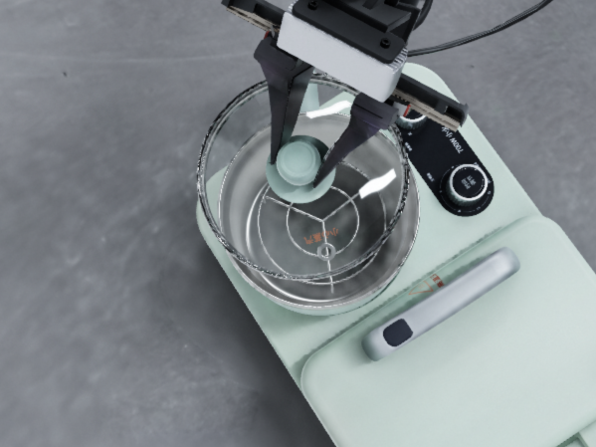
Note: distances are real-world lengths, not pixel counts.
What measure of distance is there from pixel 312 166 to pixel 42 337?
0.361 m

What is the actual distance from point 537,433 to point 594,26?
1.336 feet

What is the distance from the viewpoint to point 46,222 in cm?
76.6

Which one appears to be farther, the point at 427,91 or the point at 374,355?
the point at 374,355

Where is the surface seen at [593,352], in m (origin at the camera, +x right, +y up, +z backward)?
(0.236, -0.104, -0.625)

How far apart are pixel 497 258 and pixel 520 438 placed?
14.5 centimetres

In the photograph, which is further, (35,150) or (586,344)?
(35,150)

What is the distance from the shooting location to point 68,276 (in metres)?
0.754

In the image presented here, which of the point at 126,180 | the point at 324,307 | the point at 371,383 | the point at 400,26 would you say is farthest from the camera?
the point at 126,180

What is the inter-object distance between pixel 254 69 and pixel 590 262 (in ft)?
1.225

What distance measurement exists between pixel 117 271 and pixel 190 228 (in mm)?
81

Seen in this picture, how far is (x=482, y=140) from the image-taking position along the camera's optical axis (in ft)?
2.297

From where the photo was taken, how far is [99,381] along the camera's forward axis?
73.2 cm

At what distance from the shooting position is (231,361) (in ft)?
2.393

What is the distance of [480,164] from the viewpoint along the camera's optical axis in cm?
69.6

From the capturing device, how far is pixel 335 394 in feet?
2.066

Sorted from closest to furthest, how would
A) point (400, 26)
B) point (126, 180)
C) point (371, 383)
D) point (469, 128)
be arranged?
1. point (400, 26)
2. point (371, 383)
3. point (469, 128)
4. point (126, 180)

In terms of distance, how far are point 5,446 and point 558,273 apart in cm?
51.9

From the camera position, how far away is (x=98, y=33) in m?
0.803

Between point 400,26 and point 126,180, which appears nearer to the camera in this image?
point 400,26

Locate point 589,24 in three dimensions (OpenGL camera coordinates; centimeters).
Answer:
(28.7, 19.6, -77.7)

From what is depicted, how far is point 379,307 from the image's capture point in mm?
675

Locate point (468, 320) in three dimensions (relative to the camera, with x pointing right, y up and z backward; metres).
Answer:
(0.138, -0.078, -0.635)
